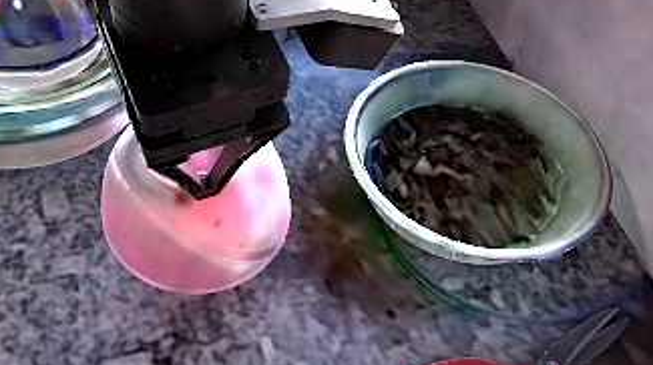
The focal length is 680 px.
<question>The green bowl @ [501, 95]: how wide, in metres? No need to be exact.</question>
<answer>0.19 metres</answer>
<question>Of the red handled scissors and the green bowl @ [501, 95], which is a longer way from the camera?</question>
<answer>the green bowl</answer>
